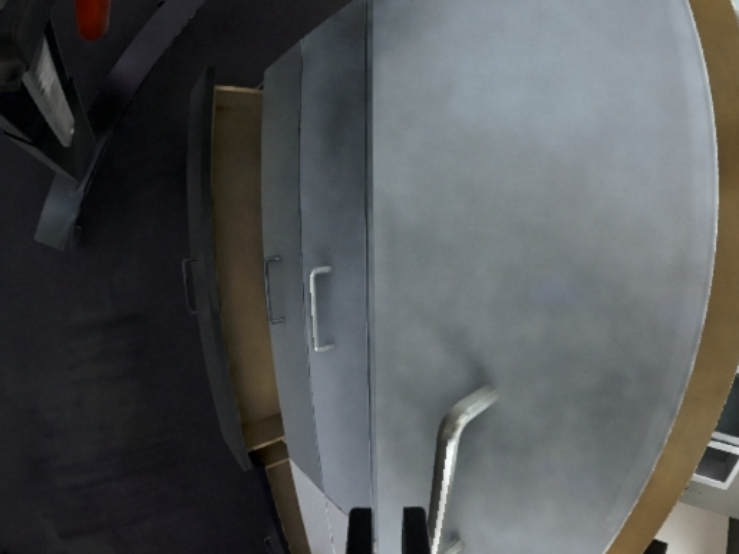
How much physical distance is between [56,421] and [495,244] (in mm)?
948

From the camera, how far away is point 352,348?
396 mm

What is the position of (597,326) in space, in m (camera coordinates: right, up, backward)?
(0.069, -0.015, -0.087)

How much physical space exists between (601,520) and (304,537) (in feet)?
3.684

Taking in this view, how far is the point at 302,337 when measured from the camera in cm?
49.7

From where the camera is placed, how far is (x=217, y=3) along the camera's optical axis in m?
0.616

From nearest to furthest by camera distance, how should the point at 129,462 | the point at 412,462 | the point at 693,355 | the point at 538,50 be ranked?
1. the point at 693,355
2. the point at 538,50
3. the point at 412,462
4. the point at 129,462

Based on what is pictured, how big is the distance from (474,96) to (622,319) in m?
0.091

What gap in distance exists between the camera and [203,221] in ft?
1.638

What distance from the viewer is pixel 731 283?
0.108m

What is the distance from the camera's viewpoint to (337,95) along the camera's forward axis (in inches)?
13.99

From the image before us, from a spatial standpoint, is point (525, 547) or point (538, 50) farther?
point (525, 547)

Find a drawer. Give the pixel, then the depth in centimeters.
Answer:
(330, 195), 38.9 centimeters

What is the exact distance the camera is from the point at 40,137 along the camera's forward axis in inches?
8.12

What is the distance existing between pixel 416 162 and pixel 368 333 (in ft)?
0.854

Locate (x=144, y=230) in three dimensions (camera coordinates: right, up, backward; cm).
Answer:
(-49.9, 10.7, -63.8)

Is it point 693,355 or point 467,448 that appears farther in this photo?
point 467,448

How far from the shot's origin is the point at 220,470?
812 mm
